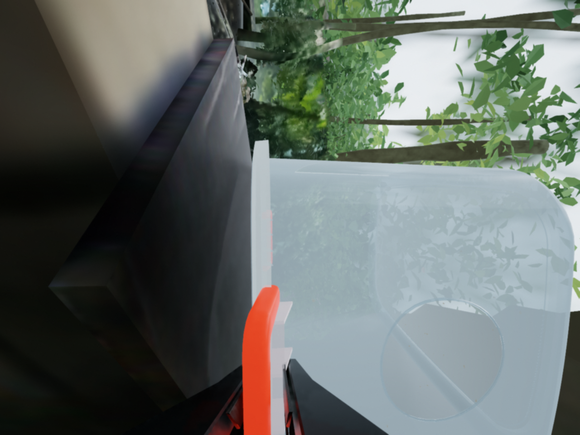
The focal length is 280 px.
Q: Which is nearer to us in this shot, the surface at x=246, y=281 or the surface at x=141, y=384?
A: surface at x=141, y=384
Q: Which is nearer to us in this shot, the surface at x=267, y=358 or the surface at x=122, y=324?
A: surface at x=267, y=358
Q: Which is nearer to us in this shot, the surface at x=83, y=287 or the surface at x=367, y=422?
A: surface at x=367, y=422
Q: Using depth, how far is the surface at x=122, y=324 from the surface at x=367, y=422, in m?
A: 0.09
